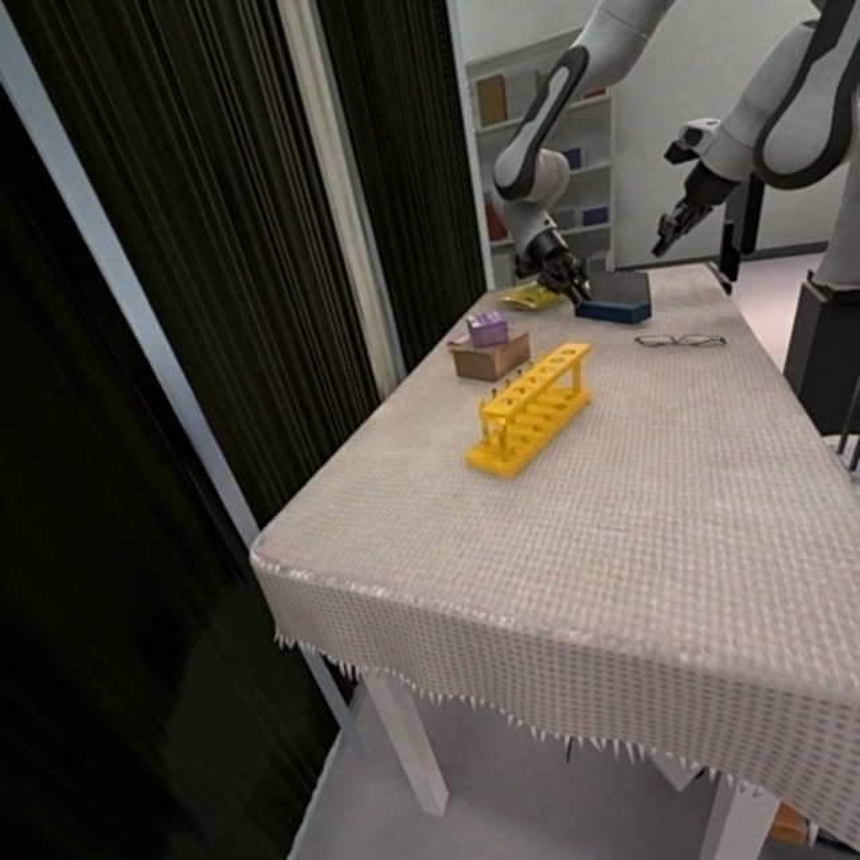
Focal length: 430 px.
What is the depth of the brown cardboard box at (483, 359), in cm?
78.1
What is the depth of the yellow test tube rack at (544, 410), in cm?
56.1
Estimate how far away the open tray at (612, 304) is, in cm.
87.7
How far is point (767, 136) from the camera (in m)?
0.541
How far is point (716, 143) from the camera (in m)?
0.650
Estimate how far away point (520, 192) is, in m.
0.867
